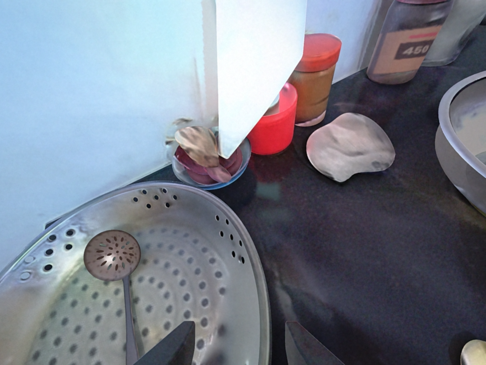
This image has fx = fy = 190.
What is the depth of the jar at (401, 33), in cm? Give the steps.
Physical size ≈ 8.7 cm
Edge pixels: (383, 23), (429, 49)
Apparent size = √((429 − 383)² + (49 − 23)²) = 53 px
Depth = focal length × physical size / apparent size = 190 × 8.7 / 53 = 31.2 cm
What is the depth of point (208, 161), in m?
0.26
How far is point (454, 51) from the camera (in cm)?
35.8
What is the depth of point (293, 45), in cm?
17.7
